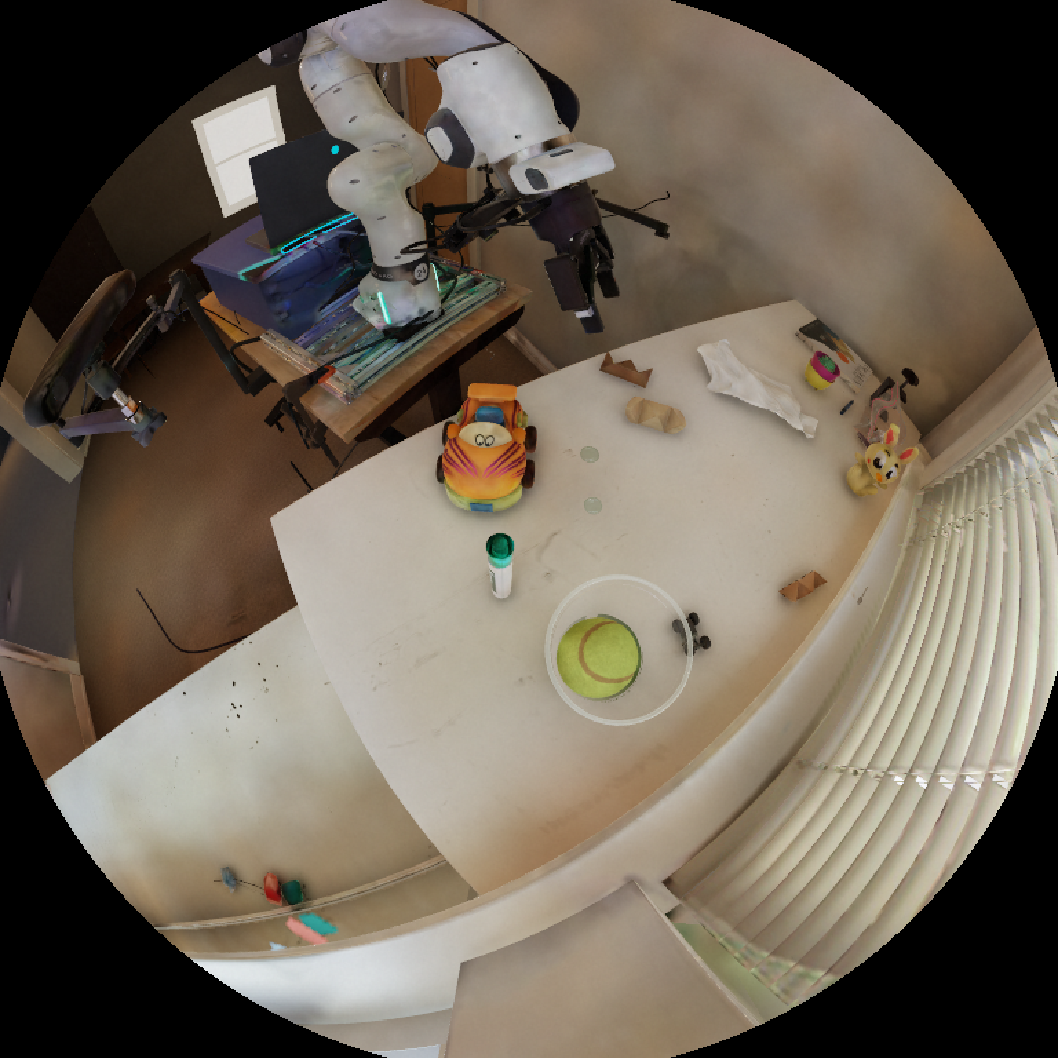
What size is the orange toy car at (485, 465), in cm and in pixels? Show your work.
Actual size ≈ 12.7 cm
Endpoints: (482, 512), (491, 384)
Apparent size = √((491 − 482)² + (512 − 384)²) = 128 px
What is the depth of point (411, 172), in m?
0.41
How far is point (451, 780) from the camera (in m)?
0.27
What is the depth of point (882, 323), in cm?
48.4
